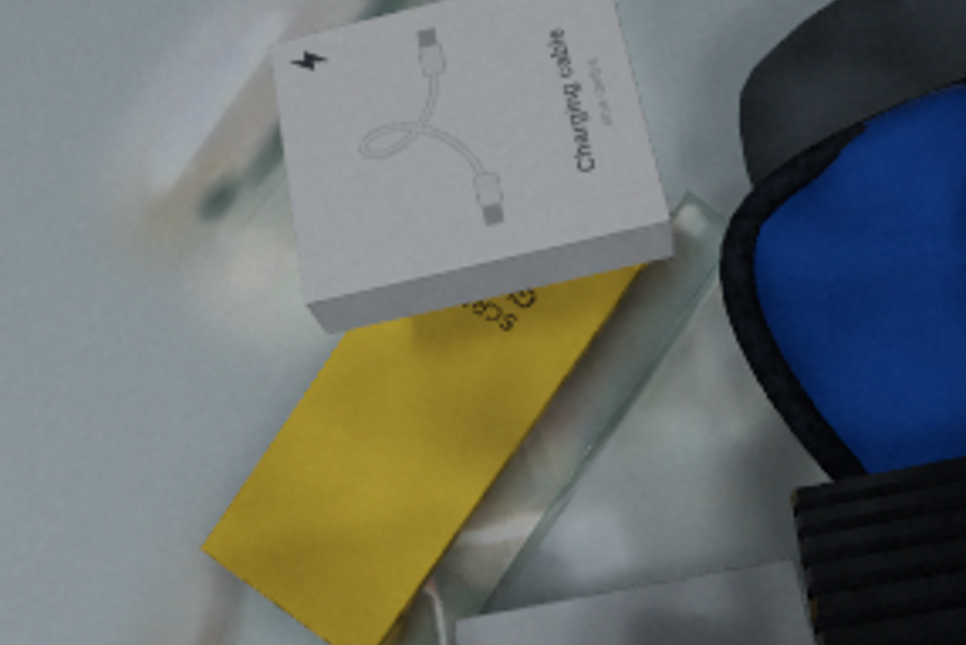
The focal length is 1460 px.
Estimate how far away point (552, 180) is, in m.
0.31
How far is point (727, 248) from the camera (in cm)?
29.2
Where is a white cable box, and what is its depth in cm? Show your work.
Location: (548, 140)
Edges: (291, 194), (641, 107)
Apparent span = sqrt((641 - 291)**2 + (194 - 107)**2) = 361 px
Real span ~ 7.9 cm
Depth = focal length * real span / apparent span = 1460 * 7.9 / 361 = 32.0 cm
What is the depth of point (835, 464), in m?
0.27
